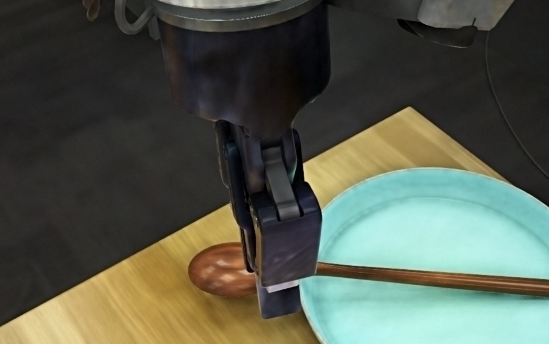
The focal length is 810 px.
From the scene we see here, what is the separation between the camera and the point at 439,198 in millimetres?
572

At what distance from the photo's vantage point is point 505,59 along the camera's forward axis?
1840mm

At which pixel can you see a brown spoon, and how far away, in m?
[498, 287], 0.504 m

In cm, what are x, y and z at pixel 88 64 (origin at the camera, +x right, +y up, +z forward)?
(-43.0, 24.8, 187.1)

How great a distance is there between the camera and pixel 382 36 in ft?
6.278

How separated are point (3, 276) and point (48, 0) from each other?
2.875 ft

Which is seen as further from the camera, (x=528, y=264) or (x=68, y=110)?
(x=68, y=110)

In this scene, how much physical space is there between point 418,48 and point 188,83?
5.234 feet

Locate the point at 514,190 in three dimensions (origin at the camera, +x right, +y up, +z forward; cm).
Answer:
(16.3, -1.2, 55.1)

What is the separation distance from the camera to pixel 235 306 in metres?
0.515

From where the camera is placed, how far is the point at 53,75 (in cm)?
184.5

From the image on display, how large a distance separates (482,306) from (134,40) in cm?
154.8

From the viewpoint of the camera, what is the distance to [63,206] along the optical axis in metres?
1.560

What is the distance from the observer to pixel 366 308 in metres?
0.509

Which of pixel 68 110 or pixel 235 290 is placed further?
pixel 68 110

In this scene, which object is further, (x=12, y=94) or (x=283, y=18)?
(x=12, y=94)

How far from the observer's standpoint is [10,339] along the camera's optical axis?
0.502 m

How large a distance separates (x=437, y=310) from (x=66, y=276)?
1052 millimetres
